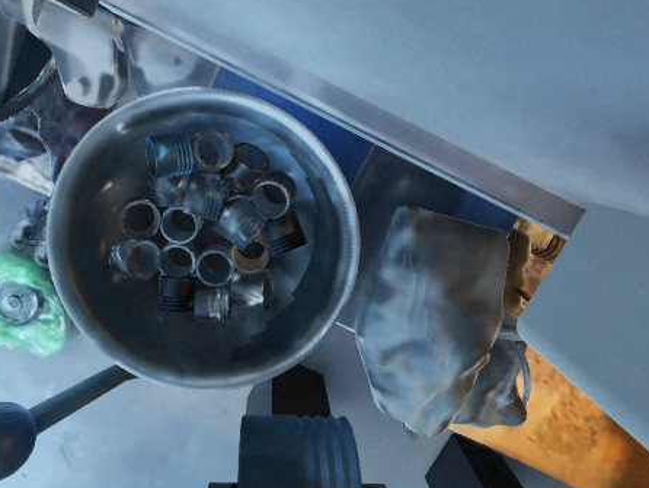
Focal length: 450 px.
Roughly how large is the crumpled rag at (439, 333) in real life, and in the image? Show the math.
Real size ≈ 14.7 cm
Edges: (421, 208), (452, 423)
Size in pixels = √((452 - 421)² + (423 - 208)²) = 217 px
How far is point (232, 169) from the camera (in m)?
0.31
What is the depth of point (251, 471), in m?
0.09
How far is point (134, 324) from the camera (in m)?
0.32
